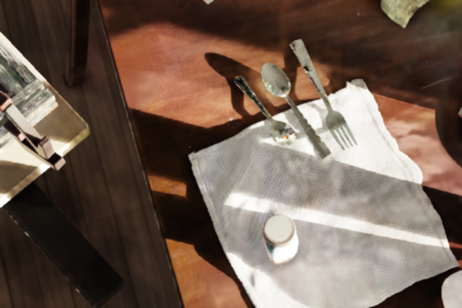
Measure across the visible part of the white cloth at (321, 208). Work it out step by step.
Real size ~ 30.1 cm
Endpoints: (278, 114), (367, 307)
Size in pixels = sqrt((367 - 278)**2 + (307 - 114)**2) = 213 px
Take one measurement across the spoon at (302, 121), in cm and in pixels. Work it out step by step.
Real size ~ 16.0 cm
Endpoints: (264, 64), (326, 156)
Size in pixels = sqrt((326 - 264)**2 + (156 - 64)**2) = 111 px
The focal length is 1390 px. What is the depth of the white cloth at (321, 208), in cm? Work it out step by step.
Depth = focal length * real size / size in pixels = 1390 * 30.1 / 213 = 196.4 cm
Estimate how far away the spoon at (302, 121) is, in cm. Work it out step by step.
Depth = focal length * real size / size in pixels = 1390 * 16.0 / 111 = 200.4 cm
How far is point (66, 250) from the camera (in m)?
2.565
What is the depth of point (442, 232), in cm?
189.6
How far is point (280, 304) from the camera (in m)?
1.867
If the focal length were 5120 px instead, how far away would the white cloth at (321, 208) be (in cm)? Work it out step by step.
Depth = focal length * real size / size in pixels = 5120 * 30.1 / 213 = 723.5 cm
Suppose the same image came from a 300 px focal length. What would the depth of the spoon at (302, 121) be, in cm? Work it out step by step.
Depth = focal length * real size / size in pixels = 300 * 16.0 / 111 = 43.2 cm
